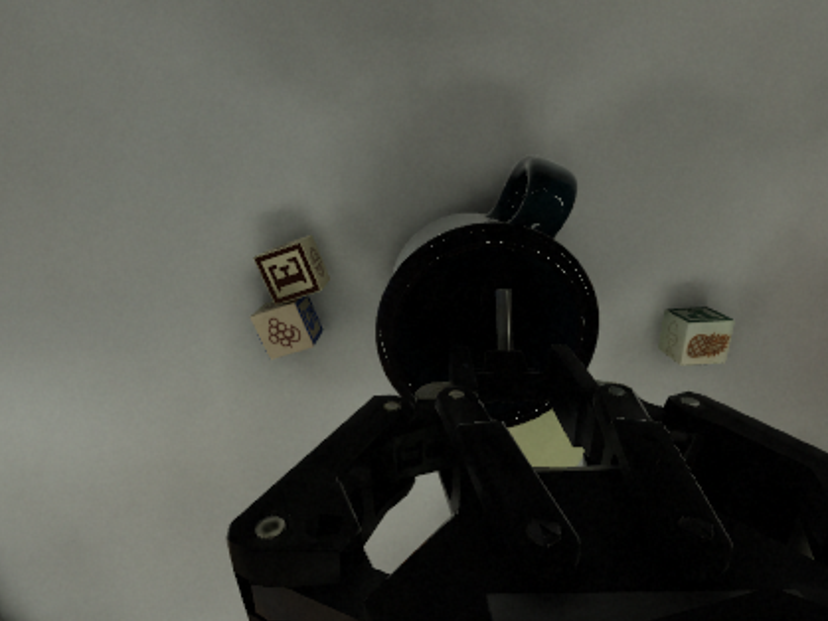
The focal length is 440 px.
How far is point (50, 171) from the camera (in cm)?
25.6
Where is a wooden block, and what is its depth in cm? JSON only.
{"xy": [285, 335], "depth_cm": 26.8}
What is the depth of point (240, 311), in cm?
29.2
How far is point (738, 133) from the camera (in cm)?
25.9
